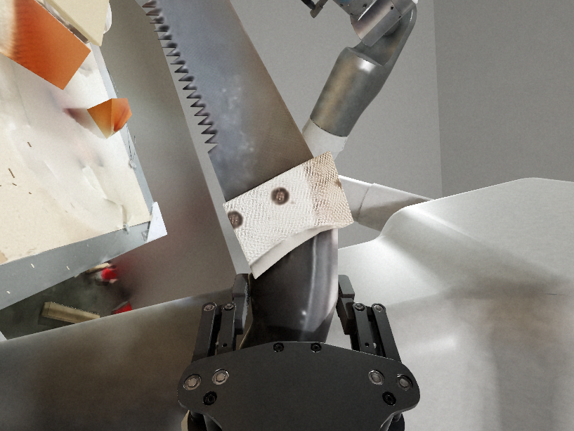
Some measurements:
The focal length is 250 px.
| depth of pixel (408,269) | 0.224 metres. |
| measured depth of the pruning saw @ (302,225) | 0.147 metres. |
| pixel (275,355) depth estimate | 0.102 metres. |
